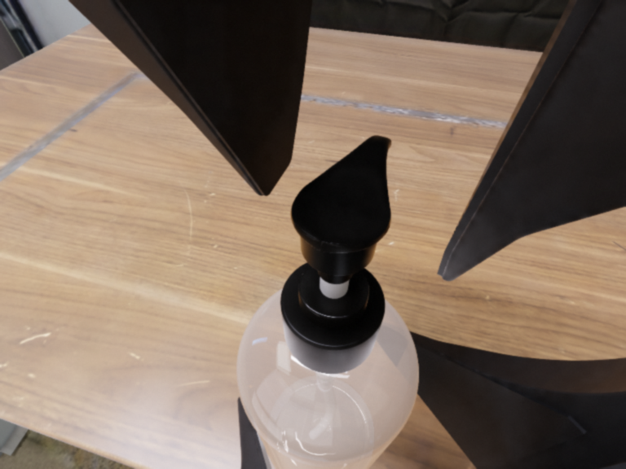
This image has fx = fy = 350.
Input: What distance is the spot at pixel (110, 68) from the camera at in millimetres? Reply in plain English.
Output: Around 575 millimeters.
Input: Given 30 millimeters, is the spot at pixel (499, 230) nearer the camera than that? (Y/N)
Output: N
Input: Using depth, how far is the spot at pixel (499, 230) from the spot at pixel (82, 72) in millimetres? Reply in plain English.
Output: About 707 millimeters apart.
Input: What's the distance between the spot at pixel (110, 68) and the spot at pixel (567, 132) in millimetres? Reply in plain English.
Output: Roughly 703 millimeters in a straight line.
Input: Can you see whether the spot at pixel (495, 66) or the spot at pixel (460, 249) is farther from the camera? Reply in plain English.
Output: The spot at pixel (495, 66), by depth.
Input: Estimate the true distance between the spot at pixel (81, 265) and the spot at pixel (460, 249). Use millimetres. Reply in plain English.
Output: That's roughly 356 millimeters.
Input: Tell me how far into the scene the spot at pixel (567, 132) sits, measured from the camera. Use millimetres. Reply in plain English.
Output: Maybe 25 millimeters.
